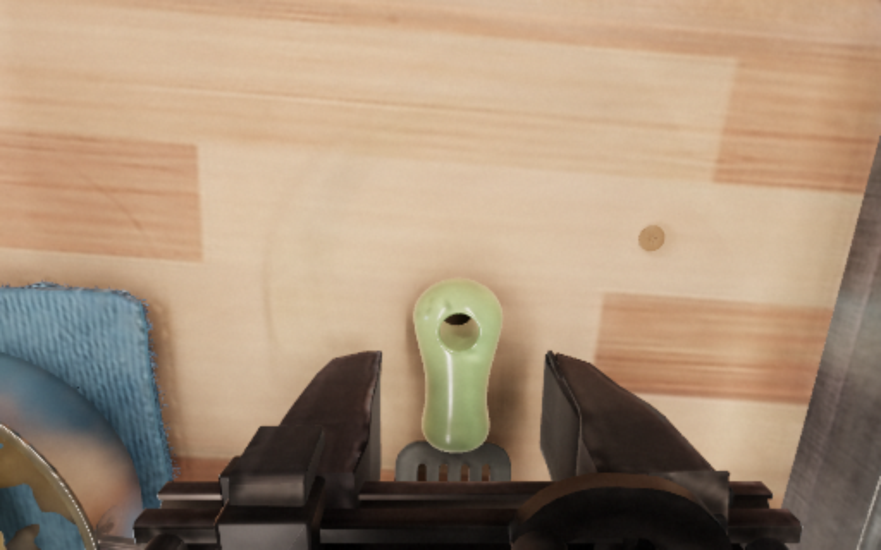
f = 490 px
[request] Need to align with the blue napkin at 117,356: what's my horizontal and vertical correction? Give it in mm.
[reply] The sideways and vertical offset from the gripper's axis to the blue napkin at 117,356 is 91 mm to the left and 4 mm up.
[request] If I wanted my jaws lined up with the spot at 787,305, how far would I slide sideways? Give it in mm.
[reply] To be in line with the spot at 787,305, the fingertips should slide 91 mm to the right.
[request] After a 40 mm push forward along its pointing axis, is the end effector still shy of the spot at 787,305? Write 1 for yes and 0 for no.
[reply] 0
